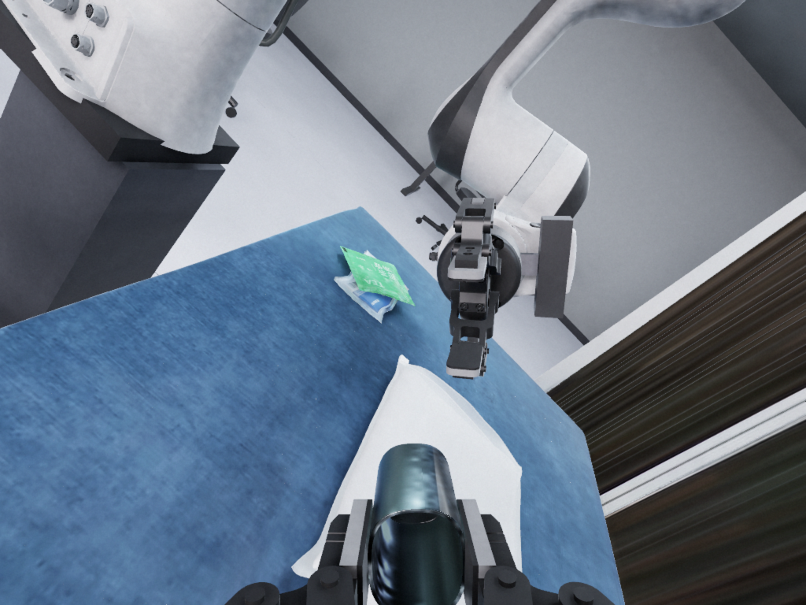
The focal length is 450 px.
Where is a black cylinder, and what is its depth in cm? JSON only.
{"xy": [417, 482], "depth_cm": 15.6}
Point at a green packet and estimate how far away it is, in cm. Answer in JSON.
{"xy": [365, 266], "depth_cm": 59.6}
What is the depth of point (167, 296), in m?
0.343
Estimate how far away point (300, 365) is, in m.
0.399
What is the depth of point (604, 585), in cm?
52.1
